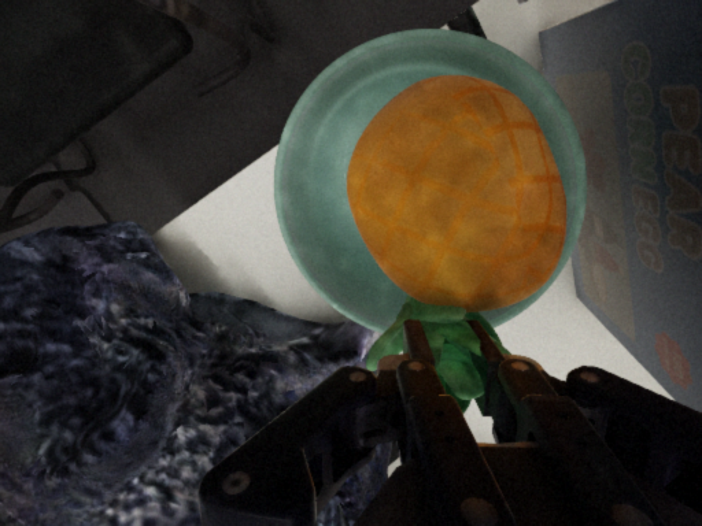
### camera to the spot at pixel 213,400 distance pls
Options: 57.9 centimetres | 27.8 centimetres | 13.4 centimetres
27.8 centimetres

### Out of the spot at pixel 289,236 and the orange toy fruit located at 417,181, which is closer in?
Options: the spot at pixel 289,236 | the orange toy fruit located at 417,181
the orange toy fruit located at 417,181

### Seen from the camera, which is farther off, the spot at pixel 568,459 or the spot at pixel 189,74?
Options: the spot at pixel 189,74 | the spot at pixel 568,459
the spot at pixel 189,74

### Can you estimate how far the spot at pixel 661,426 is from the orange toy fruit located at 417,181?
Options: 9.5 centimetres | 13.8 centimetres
9.5 centimetres

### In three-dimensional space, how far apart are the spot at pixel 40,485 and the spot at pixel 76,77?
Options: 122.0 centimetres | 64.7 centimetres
64.7 centimetres

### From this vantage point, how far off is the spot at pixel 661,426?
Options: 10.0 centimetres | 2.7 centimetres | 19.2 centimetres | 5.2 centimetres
10.0 centimetres

